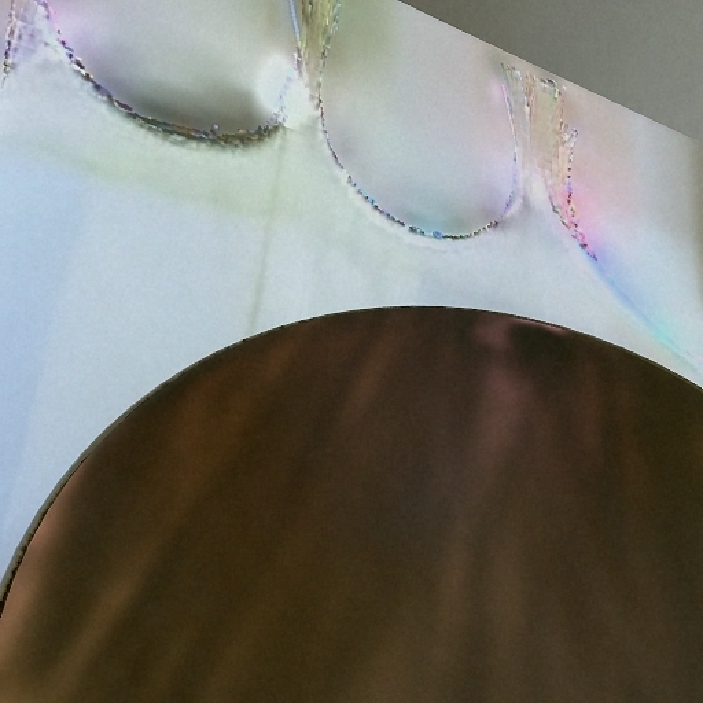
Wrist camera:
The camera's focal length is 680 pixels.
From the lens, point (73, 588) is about 3.0 inches away.
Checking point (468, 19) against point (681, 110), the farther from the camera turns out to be point (468, 19).
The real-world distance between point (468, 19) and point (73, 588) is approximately 33.0 inches.
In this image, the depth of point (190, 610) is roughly 2.9 inches.
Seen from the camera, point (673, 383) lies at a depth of 3.9 inches.
